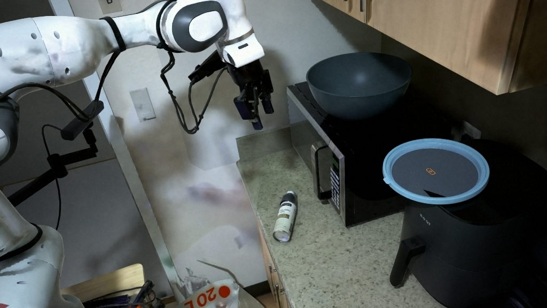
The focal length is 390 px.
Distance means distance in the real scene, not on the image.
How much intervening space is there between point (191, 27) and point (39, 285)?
0.537 meters

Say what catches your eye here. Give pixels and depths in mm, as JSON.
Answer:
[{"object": "bowl", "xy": [388, 78], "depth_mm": 1203}, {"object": "air fryer", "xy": [438, 276], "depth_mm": 898}, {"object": "round disc", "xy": [460, 174], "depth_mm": 882}]

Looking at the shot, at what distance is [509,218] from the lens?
29.97 inches

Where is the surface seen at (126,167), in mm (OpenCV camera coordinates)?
(-527, 49, 1420)

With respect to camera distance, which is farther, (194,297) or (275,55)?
(194,297)

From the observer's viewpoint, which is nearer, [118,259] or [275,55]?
[275,55]

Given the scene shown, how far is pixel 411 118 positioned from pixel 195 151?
775mm

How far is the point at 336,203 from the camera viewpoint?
3.822 ft

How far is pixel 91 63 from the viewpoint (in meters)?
0.651

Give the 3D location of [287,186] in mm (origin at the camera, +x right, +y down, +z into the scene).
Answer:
(48, 115, 1381)

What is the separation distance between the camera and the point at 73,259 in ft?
7.853

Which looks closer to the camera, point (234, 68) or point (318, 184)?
point (234, 68)

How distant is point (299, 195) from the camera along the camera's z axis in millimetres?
1334

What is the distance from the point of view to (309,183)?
1.383 meters

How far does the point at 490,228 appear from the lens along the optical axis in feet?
2.516

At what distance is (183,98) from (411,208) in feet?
2.707

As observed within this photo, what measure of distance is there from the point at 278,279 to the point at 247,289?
0.579m

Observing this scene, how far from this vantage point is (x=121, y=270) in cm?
123.7
